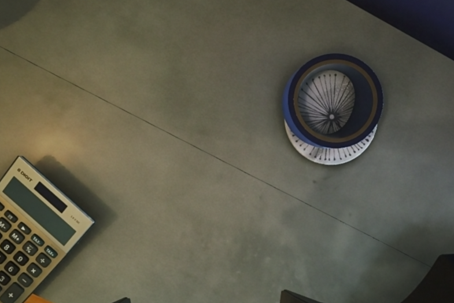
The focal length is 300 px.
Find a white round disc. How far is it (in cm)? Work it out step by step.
Position in the image: (326, 90)
Opposite edges: (301, 88), (351, 113)
Apparent size = sqrt((351 - 301)^2 + (113 - 88)^2) = 56 px
Actual size: about 6.2 cm
Depth = focal length * actual size / apparent size = 300 * 6.2 / 56 = 33.2 cm
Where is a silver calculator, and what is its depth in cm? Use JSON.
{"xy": [18, 246], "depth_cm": 30.5}
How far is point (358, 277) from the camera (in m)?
0.34
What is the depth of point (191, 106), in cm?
32.7
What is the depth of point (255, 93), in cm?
33.1
